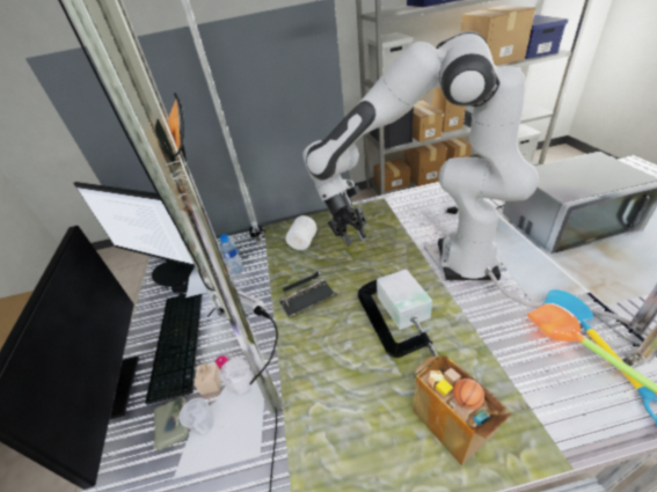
Could you tell me how far apart the white toilet paper roll @ (304,228) and the microwave oven @ (574,202) really are?
A. 2044mm
B. 989mm
C. 4220mm
Answer: B.
What is the true 3D distance from the cardboard box @ (457,438) to the clear cup @ (199,415)?
A. 1425mm
B. 659mm
Answer: B.
What's the camera's distance to the black keyboard @ (184,328)?
A. 1695mm
B. 794mm
C. 2477mm
D. 1160mm
Answer: D.
